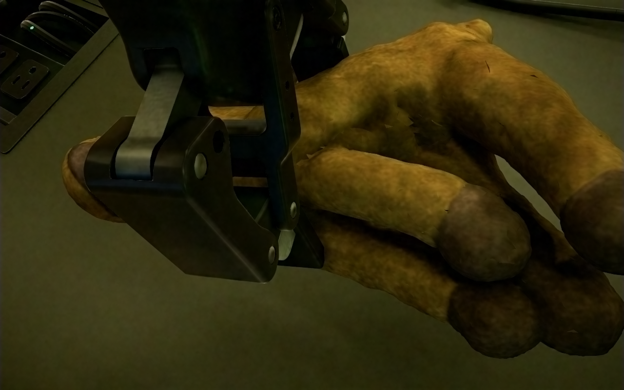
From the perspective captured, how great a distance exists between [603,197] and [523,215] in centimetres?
3.8

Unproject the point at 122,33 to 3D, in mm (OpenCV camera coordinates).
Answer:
(-44, -37, 151)

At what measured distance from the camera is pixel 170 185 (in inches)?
5.49

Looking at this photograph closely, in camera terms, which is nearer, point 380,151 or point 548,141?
point 548,141

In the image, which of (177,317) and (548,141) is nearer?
(548,141)

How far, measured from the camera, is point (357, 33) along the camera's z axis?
44.0 cm

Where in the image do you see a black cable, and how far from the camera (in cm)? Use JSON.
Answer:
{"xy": [562, 10], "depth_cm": 39.8}

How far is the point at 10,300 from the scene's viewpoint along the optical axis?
0.392m

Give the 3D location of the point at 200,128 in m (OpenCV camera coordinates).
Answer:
(-0.025, -0.015, 0.146)

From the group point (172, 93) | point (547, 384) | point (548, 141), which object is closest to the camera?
point (172, 93)

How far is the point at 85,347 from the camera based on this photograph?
1.193ft

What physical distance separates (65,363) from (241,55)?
0.857 feet

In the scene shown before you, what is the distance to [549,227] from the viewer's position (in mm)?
212

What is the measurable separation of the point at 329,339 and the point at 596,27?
0.247m

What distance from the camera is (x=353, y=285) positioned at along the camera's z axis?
34.5 cm

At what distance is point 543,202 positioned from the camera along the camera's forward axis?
34.5cm

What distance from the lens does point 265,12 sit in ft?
0.542
